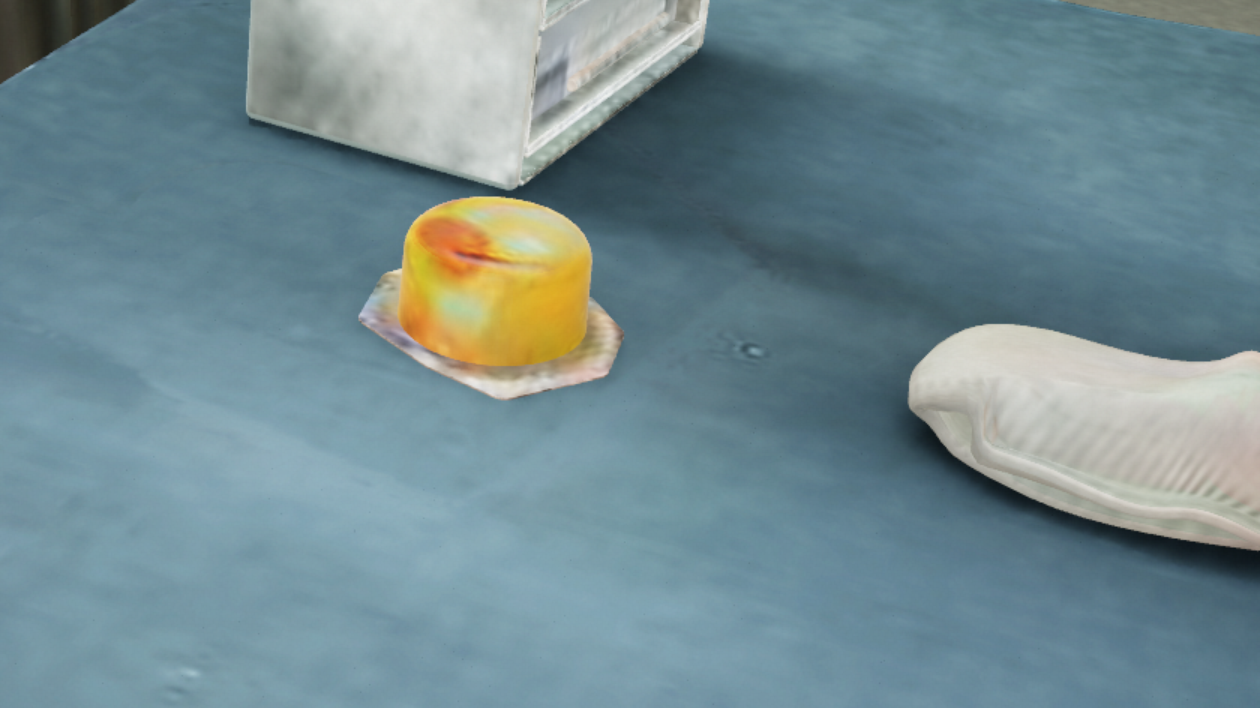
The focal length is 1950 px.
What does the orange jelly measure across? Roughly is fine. 3 inches
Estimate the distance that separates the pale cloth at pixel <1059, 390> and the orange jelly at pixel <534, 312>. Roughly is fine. 7 inches
